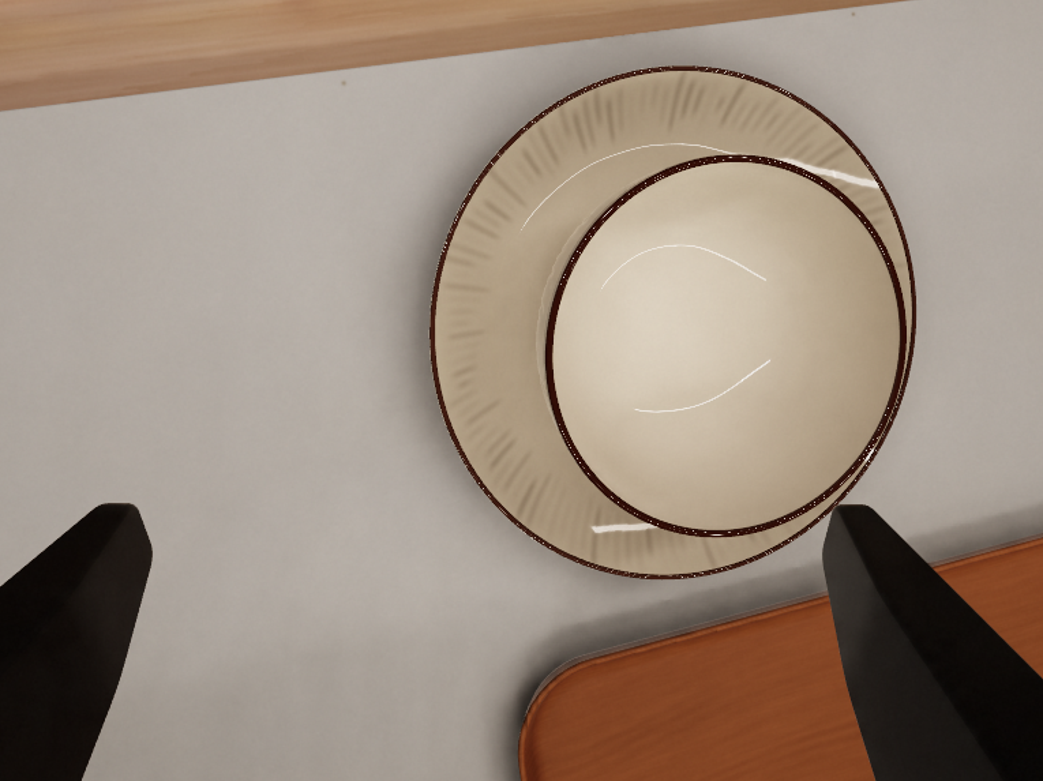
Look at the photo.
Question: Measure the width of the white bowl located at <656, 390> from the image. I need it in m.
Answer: 0.118 m

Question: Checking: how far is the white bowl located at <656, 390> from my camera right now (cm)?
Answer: 31.7 cm

